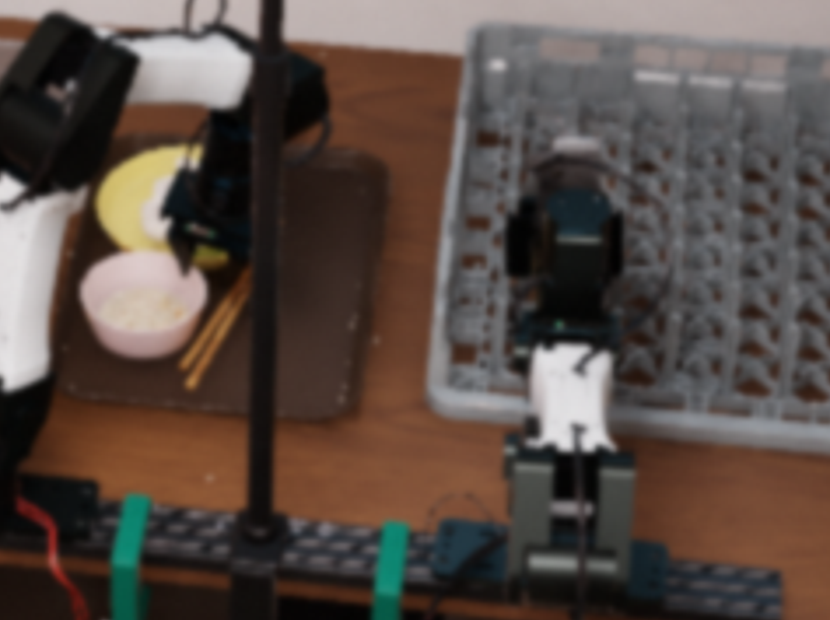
**How far from the camera would you say the pale pink bowl @ column 120, row 267 is?**
Roughly 2.97 m.

**Planning a pinch grasp on the pale pink bowl @ column 120, row 267: how wide is it?**
Roughly 0.11 m.

**Report the depth value at the grey dishwasher rack.**
Roughly 3.14 m.

